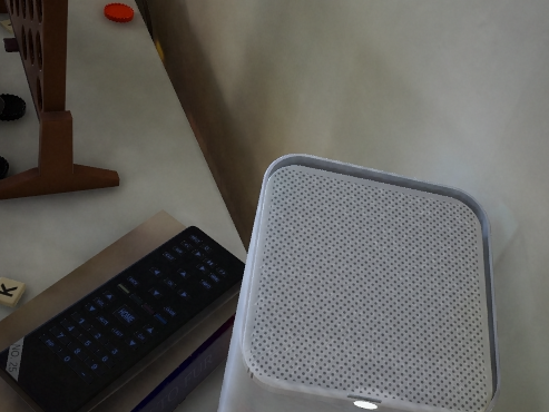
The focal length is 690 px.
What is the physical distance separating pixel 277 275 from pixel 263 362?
0.119 feet

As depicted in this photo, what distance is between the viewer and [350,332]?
0.864 ft

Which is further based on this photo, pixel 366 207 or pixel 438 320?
pixel 366 207

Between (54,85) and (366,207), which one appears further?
(54,85)

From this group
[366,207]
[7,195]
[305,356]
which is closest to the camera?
[305,356]

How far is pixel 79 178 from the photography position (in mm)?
542

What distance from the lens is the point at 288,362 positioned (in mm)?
252

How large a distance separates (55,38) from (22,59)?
0.132m

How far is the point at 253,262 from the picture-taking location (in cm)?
27.3

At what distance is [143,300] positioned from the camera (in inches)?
16.77

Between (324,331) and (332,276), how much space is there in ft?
0.079

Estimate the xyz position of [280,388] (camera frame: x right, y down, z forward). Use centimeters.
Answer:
(0.2, 6.5, 24.7)

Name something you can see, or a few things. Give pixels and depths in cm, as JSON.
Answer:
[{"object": "brown game rack", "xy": [46, 11], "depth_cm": 44.6}, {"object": "black remote", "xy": [96, 331], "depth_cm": 40.3}, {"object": "red disc", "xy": [113, 11], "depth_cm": 74.3}]

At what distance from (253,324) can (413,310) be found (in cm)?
6.5

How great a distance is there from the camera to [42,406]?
1.194 ft

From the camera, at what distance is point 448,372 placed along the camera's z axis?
0.261 m

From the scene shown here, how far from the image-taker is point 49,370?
379 millimetres

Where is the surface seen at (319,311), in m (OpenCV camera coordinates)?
(0.017, 0.041, 0.266)
